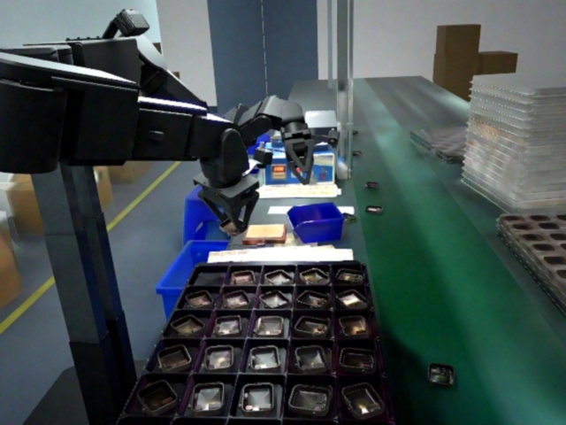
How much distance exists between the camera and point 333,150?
2.023 m

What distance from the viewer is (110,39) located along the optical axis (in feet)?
3.204

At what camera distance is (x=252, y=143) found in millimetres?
1345

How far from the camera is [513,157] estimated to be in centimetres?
127.6

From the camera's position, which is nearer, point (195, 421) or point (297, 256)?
point (195, 421)

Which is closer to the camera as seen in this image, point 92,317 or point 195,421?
point 195,421

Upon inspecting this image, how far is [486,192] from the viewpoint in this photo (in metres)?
1.431

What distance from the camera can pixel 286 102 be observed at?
3.962 feet

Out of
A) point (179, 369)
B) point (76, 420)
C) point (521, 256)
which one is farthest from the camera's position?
point (76, 420)

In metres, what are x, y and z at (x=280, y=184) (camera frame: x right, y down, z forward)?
(-0.007, -0.091, 1.577)

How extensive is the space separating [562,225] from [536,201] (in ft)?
0.571

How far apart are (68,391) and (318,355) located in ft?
3.981

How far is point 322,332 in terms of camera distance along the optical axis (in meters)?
0.669

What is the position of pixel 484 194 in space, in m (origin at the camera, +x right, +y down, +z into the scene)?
(0.601, -0.054, 1.445)

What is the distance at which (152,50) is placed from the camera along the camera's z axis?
46.94 inches

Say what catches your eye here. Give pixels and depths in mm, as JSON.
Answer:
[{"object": "blue plastic bin", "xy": [328, 217], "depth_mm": 1276}, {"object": "white card sheet strip", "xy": [302, 252], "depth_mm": 1134}]

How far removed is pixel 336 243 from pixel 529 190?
534 mm

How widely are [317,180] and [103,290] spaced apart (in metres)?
0.726
